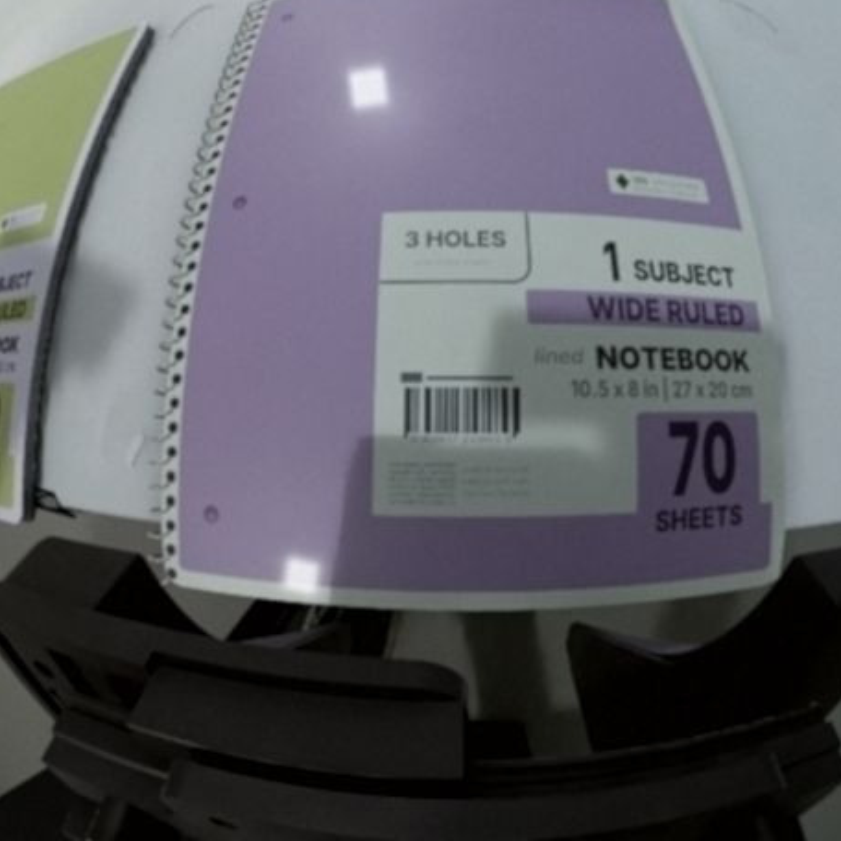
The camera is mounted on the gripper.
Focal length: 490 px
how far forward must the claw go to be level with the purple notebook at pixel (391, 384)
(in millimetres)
25 millimetres.
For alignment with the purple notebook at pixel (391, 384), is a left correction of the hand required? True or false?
True.
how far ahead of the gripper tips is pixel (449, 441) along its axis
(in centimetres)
1.6 centimetres.
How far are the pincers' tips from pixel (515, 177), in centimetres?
15.2 centimetres.
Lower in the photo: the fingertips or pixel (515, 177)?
The fingertips.
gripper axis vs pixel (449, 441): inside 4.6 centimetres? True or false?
False.
